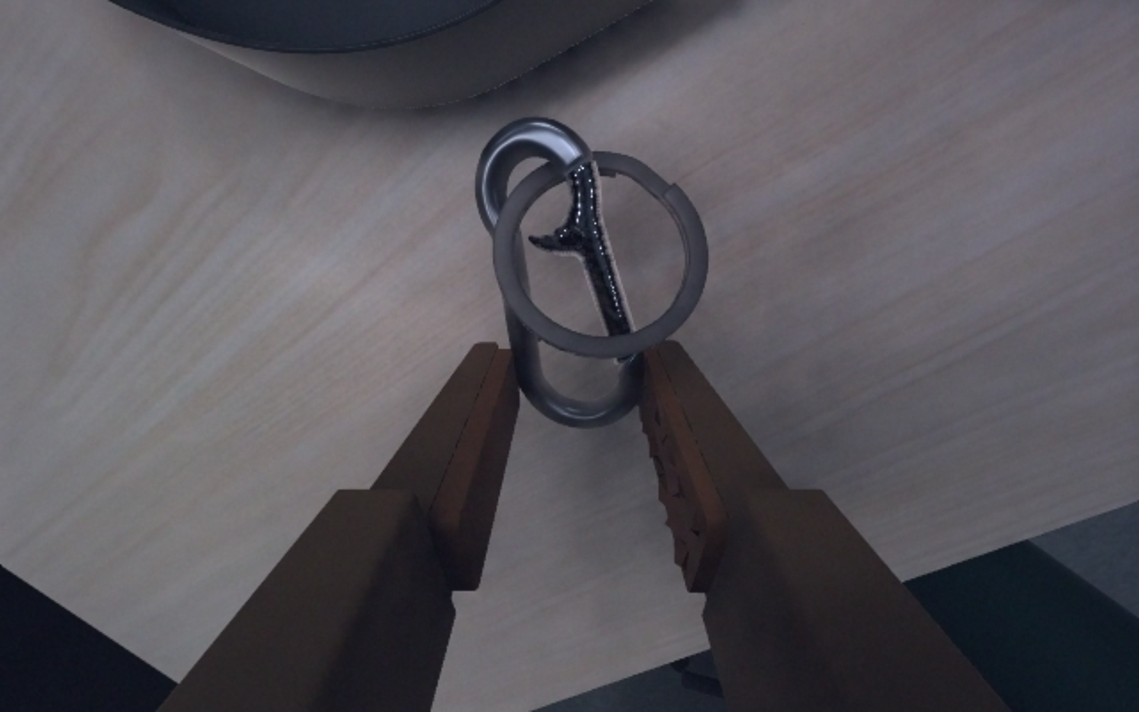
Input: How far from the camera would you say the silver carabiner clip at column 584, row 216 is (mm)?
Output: 48 mm
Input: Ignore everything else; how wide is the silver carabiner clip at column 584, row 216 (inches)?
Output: 1.2 in
